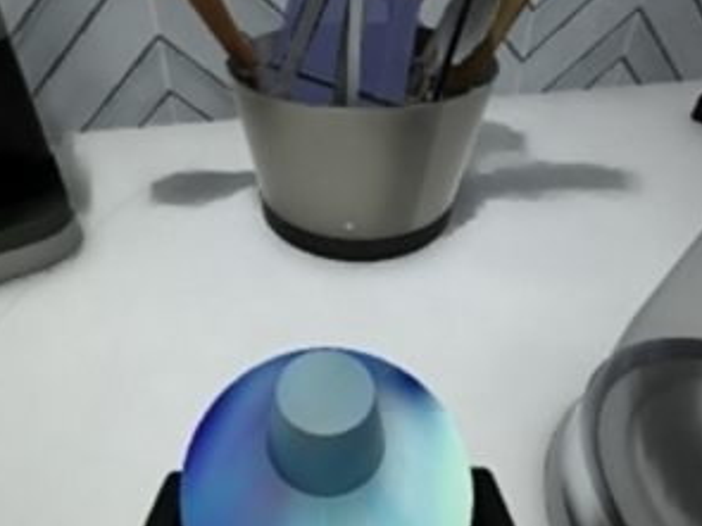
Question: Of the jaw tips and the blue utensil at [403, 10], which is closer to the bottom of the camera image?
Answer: the jaw tips

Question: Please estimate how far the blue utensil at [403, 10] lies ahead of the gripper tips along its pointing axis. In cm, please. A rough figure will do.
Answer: around 22 cm

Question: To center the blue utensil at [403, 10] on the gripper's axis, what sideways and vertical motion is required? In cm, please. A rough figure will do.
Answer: 5 cm right, 15 cm up

